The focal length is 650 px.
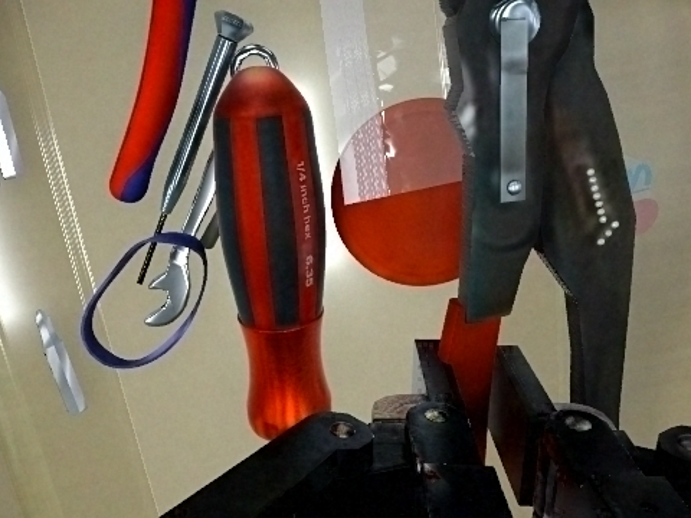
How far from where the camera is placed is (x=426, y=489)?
0.313 ft

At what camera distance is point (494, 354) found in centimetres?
15.4

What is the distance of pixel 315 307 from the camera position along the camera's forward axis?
0.637ft

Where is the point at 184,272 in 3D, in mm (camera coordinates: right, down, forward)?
(-52, 4, 209)

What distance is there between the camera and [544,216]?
14.4 centimetres

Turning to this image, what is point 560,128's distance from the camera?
0.139m

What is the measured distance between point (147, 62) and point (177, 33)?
1.2cm

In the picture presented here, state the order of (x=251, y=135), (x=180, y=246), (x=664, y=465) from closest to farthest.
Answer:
(x=664, y=465) < (x=251, y=135) < (x=180, y=246)

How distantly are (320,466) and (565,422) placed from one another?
4.9 centimetres

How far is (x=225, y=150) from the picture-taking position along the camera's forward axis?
172 millimetres

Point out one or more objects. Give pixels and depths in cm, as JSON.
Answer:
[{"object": "red screwdriver", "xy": [272, 144], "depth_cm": 16.9}, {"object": "small wrench", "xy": [166, 314], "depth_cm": 21.2}, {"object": "thin steel screwdriver", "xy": [184, 157], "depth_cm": 19.7}, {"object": "flat red lid", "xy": [425, 245], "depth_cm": 20.9}, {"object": "blue rubber band", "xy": [88, 340], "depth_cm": 21.4}]

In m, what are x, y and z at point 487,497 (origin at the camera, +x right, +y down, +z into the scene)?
(0.020, 0.034, 0.095)

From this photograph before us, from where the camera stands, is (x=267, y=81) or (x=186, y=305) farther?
(x=186, y=305)

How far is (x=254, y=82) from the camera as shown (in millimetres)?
169

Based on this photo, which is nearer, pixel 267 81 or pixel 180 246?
pixel 267 81

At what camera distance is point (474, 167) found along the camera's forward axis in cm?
13.8

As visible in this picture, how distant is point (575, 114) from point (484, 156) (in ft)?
0.069
